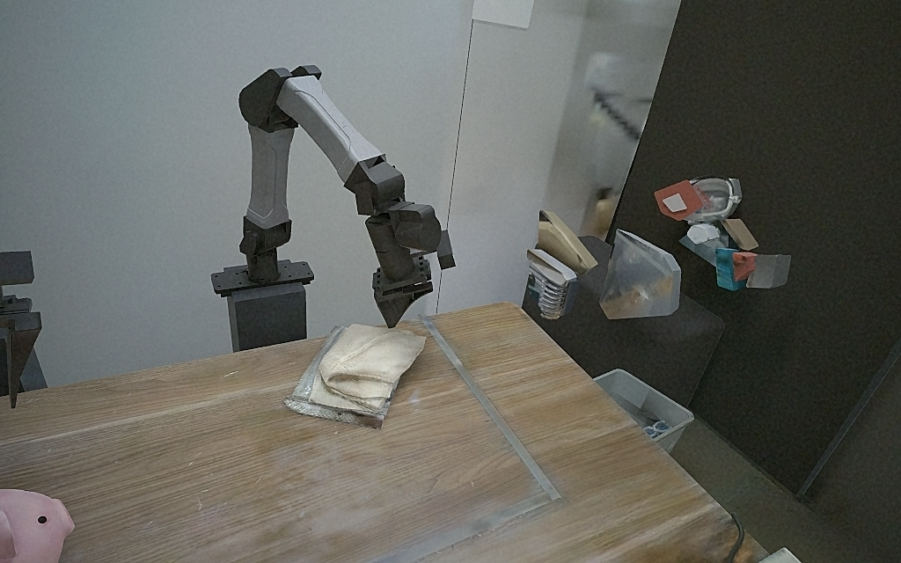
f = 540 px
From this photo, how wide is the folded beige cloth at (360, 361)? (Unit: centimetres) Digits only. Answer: 13.1
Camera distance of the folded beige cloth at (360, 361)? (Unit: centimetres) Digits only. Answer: 86.9
